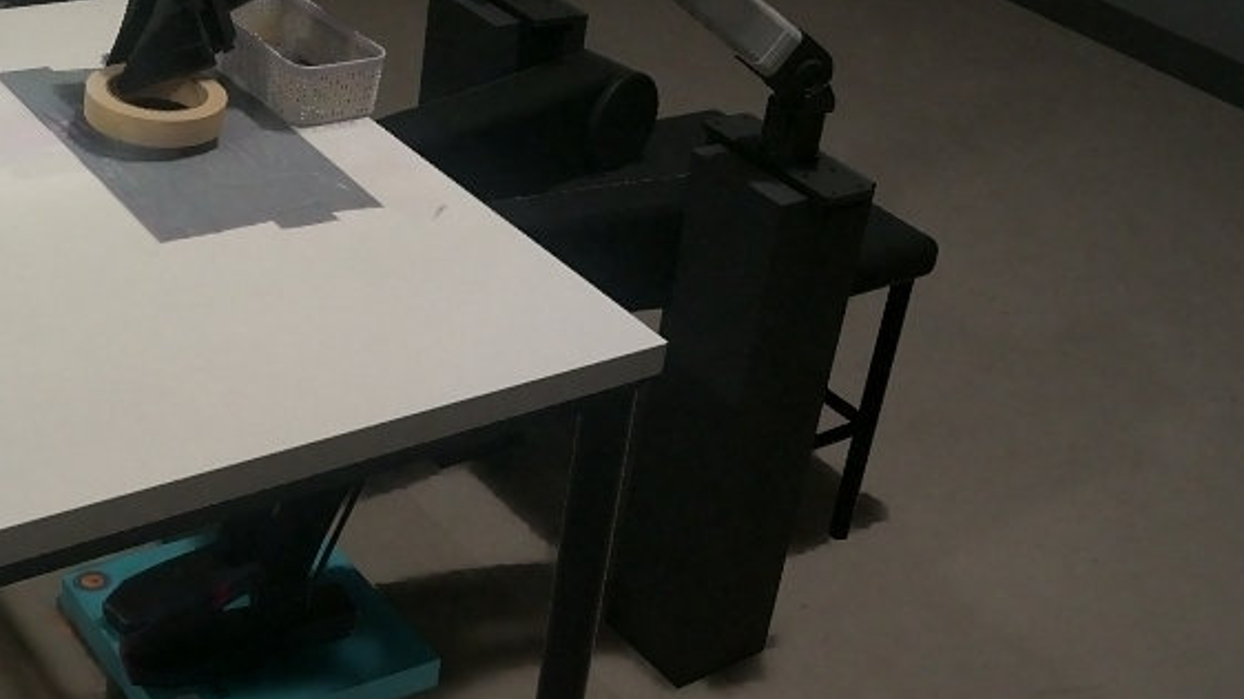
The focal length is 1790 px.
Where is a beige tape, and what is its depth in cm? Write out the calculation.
Location: (206, 102)
Opposite edges: (84, 99), (225, 116)
Size in the image = sqrt((225 - 84)**2 + (116 - 99)**2) = 142 px
True size ~ 10.9 cm
Distance from the camera = focal length * true size / size in the image = 1790 * 10.9 / 142 = 137.4 cm
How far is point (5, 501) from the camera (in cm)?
101.4
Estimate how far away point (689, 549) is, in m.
2.033
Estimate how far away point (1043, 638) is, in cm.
230.7
